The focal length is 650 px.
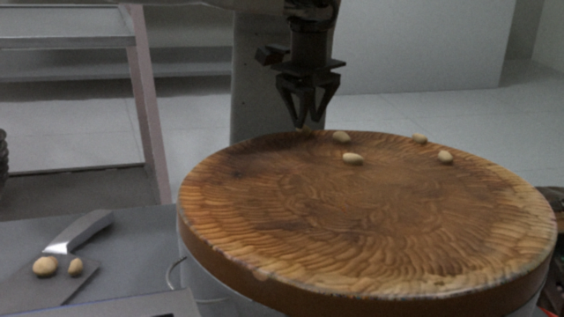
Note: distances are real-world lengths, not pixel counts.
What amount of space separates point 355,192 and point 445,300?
0.246 meters

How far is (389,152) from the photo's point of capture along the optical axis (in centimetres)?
100.4

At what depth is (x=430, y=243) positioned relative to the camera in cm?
74.3

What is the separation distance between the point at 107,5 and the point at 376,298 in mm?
2158

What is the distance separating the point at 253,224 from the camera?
0.767 meters

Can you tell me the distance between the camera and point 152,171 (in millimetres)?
2804

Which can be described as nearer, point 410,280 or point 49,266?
point 410,280

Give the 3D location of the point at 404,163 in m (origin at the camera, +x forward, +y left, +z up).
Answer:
(0.967, -0.180, -0.007)

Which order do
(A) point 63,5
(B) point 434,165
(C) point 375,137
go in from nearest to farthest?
(B) point 434,165
(C) point 375,137
(A) point 63,5

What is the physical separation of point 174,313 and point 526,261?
381mm

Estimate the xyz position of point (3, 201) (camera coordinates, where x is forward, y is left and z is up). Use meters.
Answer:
(2.436, 1.034, -0.159)

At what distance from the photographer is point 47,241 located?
3.095 feet

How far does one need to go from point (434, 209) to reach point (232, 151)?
12.48 inches

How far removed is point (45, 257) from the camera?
0.867 m

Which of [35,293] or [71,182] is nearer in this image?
[35,293]

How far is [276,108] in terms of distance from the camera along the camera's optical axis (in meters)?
1.253

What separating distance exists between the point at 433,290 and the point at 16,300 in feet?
1.655

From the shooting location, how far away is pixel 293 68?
0.994 meters

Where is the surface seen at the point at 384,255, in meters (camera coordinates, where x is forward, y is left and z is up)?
(0.715, -0.112, -0.106)

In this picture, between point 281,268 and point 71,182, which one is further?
point 71,182

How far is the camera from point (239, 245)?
0.721m

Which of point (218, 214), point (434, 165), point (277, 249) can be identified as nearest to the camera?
point (277, 249)

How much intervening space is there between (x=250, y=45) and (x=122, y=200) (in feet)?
4.791
